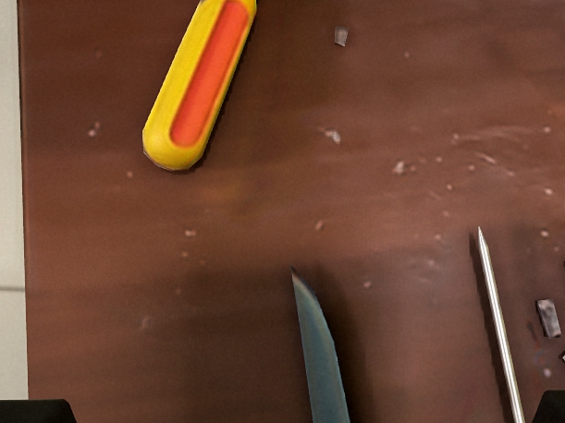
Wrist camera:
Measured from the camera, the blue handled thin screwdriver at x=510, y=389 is 181 millimeters away.
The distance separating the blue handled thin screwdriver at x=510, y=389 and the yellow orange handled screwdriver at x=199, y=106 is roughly 198 millimeters.
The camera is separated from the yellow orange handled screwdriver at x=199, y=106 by 204 millimeters.
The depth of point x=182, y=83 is 203 millimeters.
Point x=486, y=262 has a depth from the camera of 192 millimeters.
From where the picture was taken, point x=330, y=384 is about 193 millimeters away.
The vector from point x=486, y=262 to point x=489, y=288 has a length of 12 millimeters.
